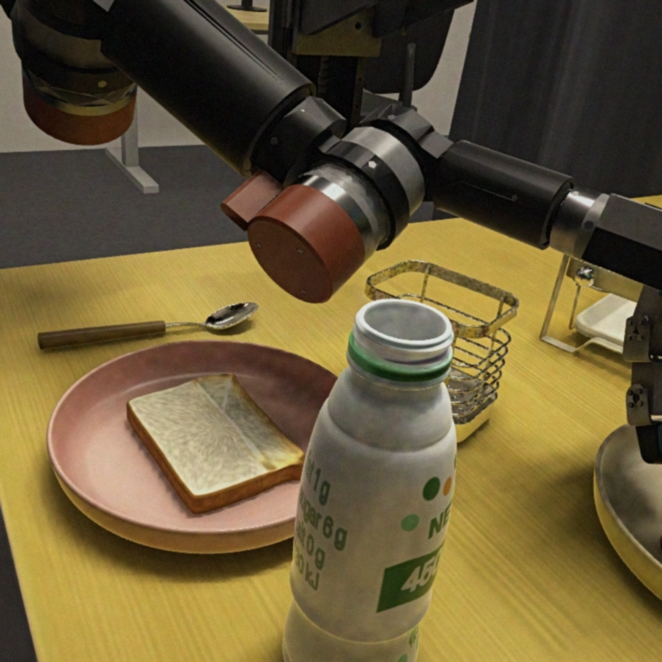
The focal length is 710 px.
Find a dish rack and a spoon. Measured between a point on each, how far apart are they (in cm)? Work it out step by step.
Dish rack: pixel (575, 271), depth ≈ 65.7 cm
Spoon: pixel (66, 336), depth ≈ 58.3 cm
Offset across the image ≈ 44.7 cm
Depth offset = 65.7 - 58.3 = 7.4 cm
Distance = √(offset across the image² + depth offset²) = √(44.7² + 7.4²) = 45.3 cm
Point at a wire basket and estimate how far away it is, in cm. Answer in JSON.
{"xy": [469, 405], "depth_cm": 56.9}
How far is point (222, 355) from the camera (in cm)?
56.6
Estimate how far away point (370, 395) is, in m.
0.26
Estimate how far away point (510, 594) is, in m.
0.41
